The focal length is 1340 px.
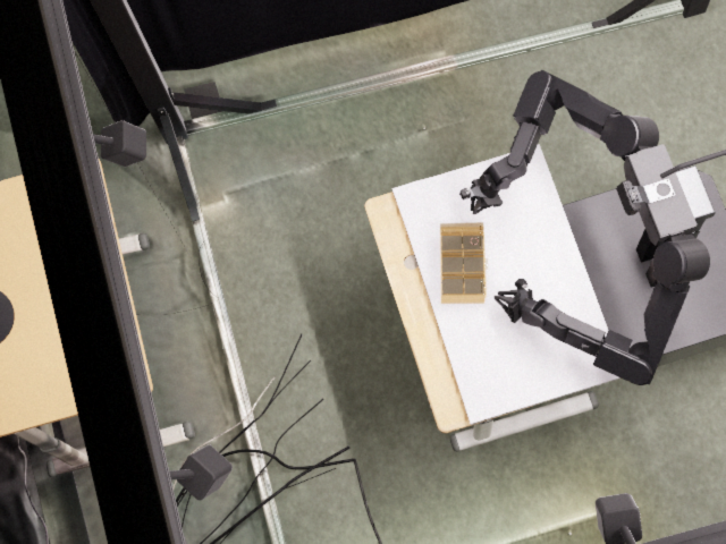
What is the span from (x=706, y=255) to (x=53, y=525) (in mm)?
2421

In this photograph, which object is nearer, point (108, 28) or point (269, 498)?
point (108, 28)

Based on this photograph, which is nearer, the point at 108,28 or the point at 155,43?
the point at 108,28

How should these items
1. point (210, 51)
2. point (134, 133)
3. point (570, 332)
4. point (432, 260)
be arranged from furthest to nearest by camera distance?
point (210, 51)
point (432, 260)
point (570, 332)
point (134, 133)

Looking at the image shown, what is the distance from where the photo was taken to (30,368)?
4.067m

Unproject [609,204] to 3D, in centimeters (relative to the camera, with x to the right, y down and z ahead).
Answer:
(85.6, -23.4, 465.2)

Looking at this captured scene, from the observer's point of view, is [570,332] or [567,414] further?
[567,414]

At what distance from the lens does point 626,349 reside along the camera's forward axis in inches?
154.58

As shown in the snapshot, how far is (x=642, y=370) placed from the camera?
3.905 m

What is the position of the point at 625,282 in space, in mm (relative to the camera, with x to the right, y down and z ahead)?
(895, 37, 4568)

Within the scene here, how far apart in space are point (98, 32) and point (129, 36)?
10.0 centimetres

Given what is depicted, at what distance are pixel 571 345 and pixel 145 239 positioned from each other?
5.679 feet

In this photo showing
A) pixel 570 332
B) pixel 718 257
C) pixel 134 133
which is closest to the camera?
pixel 134 133

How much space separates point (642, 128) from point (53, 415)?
1930 millimetres

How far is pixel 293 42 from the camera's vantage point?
197.75 inches

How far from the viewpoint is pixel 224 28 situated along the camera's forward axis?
4742 millimetres

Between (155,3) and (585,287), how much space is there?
1.692 m

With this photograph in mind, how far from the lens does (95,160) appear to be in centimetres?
280.3

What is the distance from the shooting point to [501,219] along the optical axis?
4288 millimetres

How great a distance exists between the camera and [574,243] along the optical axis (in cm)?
425.0

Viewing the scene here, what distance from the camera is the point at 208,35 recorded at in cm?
476.7

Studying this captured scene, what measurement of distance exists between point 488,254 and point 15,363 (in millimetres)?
1504

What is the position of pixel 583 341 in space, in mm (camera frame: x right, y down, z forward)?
(654, 207, 3974)
